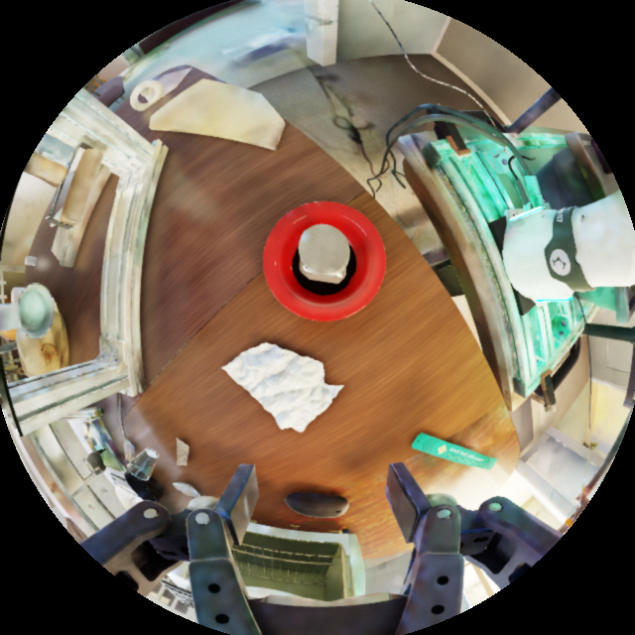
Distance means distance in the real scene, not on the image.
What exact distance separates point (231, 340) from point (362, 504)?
1.298 ft

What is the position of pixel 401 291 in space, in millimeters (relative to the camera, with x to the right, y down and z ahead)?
(119, -37, 305)

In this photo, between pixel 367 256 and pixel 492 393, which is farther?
pixel 492 393

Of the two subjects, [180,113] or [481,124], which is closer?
[481,124]

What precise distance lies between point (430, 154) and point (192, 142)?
17.01 inches

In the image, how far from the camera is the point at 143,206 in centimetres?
28.4

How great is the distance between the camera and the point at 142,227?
11.30 inches

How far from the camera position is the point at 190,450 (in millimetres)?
330

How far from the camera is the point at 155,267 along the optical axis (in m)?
0.31

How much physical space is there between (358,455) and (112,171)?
2.196ft

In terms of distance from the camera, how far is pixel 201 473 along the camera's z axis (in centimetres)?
33.4

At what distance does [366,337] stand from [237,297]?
7.54 inches

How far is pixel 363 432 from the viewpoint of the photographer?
1.050 ft

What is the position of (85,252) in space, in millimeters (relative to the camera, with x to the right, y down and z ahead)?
(-533, -149, 309)

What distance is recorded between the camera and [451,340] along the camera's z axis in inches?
12.14

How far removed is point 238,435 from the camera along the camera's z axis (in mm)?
325
